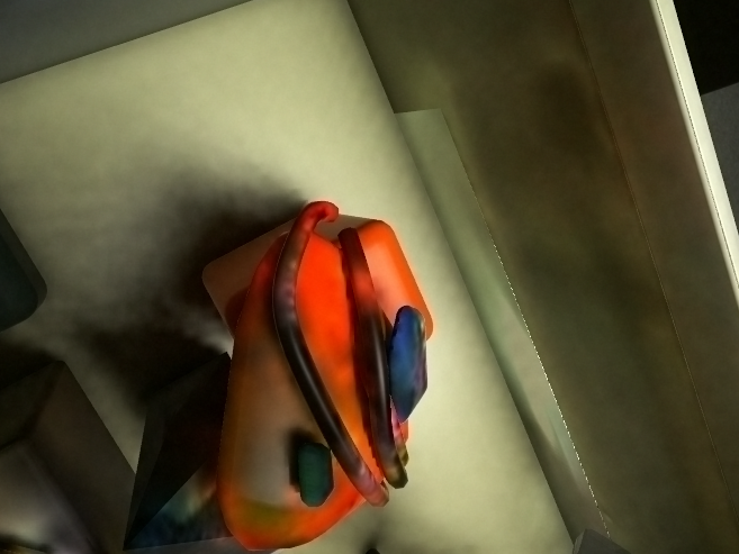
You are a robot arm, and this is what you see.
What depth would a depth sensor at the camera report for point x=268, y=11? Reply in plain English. 280 mm or so.
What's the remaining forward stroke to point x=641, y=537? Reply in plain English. 136 mm.
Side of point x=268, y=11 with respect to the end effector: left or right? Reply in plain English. For point x=268, y=11, it's left.
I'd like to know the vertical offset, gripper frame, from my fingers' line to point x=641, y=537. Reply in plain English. Move 155 mm down.
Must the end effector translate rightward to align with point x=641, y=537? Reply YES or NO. YES.
